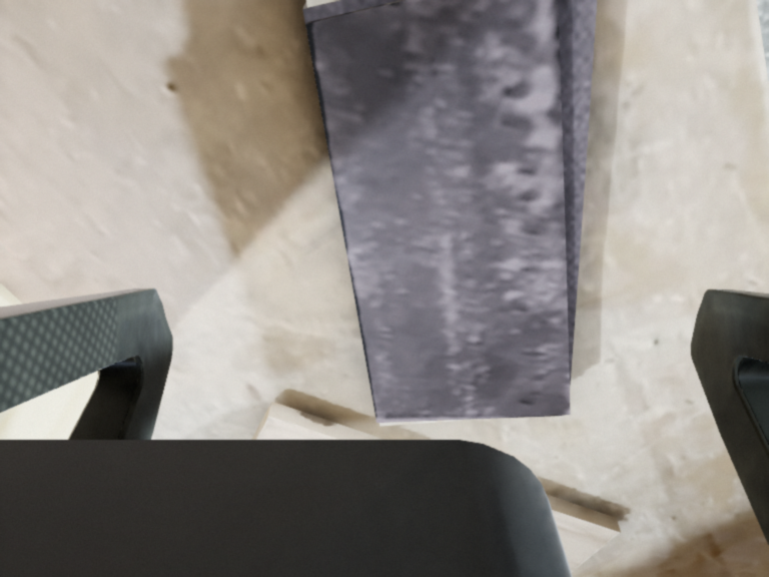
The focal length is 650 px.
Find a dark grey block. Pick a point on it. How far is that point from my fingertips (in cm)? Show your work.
Where the fingertips would meet: pixel (431, 324), depth ≈ 11.6 cm
Dark grey block: pixel (484, 330), depth ≈ 20.3 cm
Forward = object depth − fingertip depth = 20.3 − 11.6 = 8.7 cm
Right of the fingertips ≈ 2.3 cm
Down from the fingertips ≈ 0.7 cm
Straight-line distance = √(forward² + right² + down²) = √(8.7² + 2.3² + 0.7²) = 9.0 cm
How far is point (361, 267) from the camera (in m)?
0.190
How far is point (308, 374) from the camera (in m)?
0.233
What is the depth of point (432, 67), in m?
0.154
